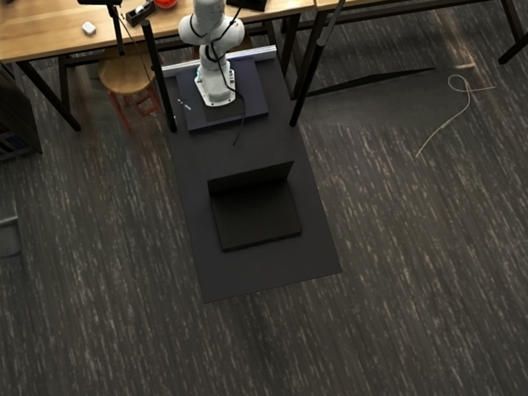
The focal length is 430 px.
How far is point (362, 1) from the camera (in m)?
2.035
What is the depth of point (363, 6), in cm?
211.1
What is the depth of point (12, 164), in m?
2.990
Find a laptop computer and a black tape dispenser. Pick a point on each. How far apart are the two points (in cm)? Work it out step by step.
Laptop computer: pixel (235, 196), depth ≈ 189.7 cm
Black tape dispenser: pixel (131, 14), depth ≈ 202.7 cm
Difference across the image ≈ 98.1 cm
Depth difference = 202.7 - 189.7 = 13.0 cm
Distance = √(difference across the image² + depth difference²) = √(98.1² + 13.0²) = 99.0 cm
